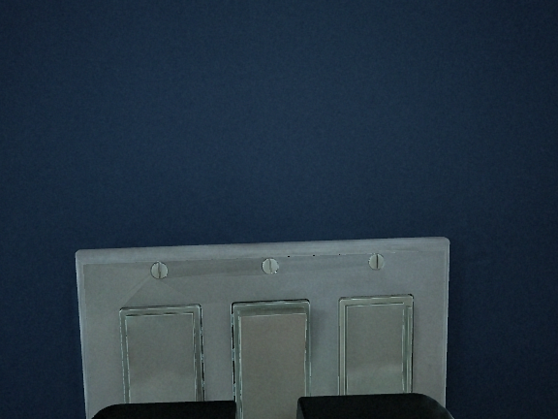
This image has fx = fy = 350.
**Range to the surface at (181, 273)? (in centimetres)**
14.1 centimetres

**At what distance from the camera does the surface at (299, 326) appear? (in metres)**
0.146 metres

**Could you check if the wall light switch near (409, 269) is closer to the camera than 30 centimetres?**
Yes

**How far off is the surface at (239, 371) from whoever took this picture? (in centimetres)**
14.8 centimetres

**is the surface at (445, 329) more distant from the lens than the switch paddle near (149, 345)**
Yes

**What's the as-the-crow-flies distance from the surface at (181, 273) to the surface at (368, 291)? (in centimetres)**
8.0 centimetres

